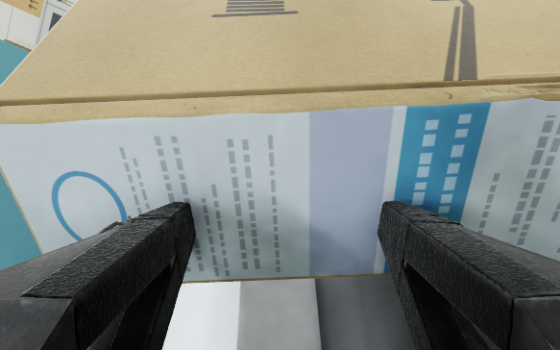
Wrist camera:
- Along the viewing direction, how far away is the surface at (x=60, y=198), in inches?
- Around 5.5 in.
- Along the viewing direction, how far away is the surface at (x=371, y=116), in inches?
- Around 4.9 in.
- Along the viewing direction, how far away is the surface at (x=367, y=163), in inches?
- Around 5.3 in.
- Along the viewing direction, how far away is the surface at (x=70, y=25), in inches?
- Around 6.6 in.
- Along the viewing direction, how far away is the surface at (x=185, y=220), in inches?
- Around 5.4 in.
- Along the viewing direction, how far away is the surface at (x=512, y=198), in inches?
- Around 5.7 in.
